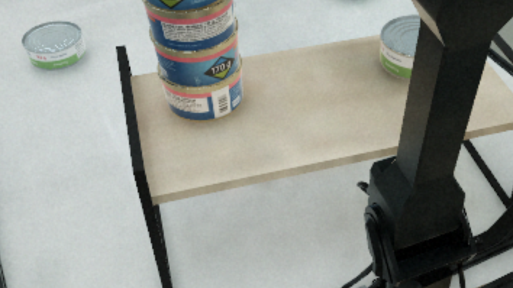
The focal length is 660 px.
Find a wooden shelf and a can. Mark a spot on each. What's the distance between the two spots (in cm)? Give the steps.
Wooden shelf: pixel (344, 110), depth: about 68.7 cm
Can: pixel (52, 55), depth: about 95.3 cm
Offset in the image plane: about 43.5 cm
Depth offset = 95.3 - 68.7 = 26.6 cm
Distance = sqrt(offset in the image plane^2 + depth offset^2) = sqrt(43.5^2 + 26.6^2) = 51.0 cm
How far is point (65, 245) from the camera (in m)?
0.740
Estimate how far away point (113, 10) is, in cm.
109.4
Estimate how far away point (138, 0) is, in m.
1.118
